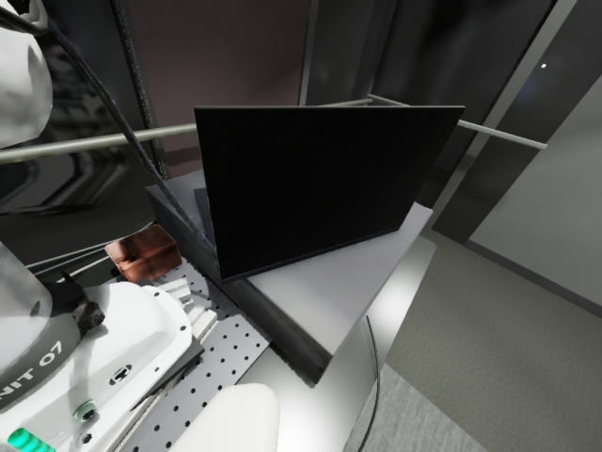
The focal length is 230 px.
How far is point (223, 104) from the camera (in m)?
1.195
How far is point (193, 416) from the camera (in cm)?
30.9
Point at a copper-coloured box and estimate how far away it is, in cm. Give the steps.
Location: (150, 246)
Endpoints: (135, 233), (154, 279)
Size in pixels = √((154 - 135)² + (279 - 233)²) = 50 px
True size ≈ 9.3 cm
Depth = focal length × true size / size in pixels = 230 × 9.3 / 50 = 42.8 cm
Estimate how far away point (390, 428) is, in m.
1.054
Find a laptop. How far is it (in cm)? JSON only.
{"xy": [317, 200], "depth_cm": 30.9}
